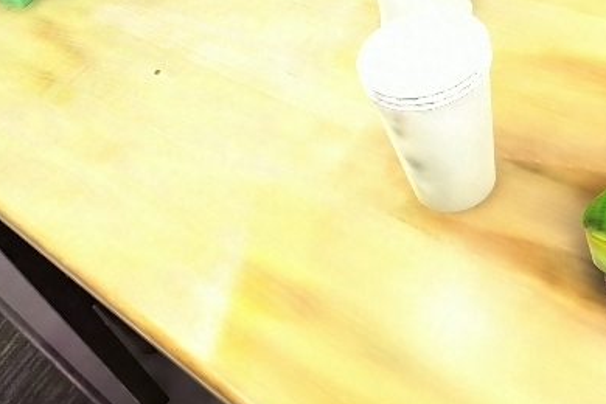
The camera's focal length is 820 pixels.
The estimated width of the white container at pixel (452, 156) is seven centimetres.
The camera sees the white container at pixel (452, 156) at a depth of forty-nine centimetres.
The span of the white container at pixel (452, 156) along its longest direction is thirteen centimetres.
